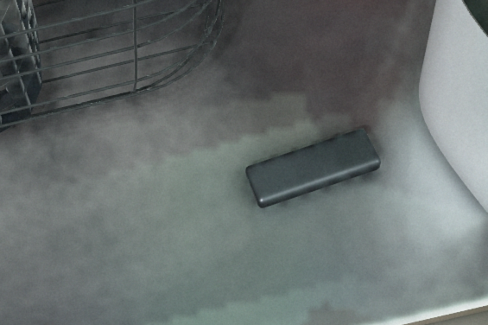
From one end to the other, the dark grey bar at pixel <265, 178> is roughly four centimetres.
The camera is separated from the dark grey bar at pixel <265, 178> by twenty centimetres.
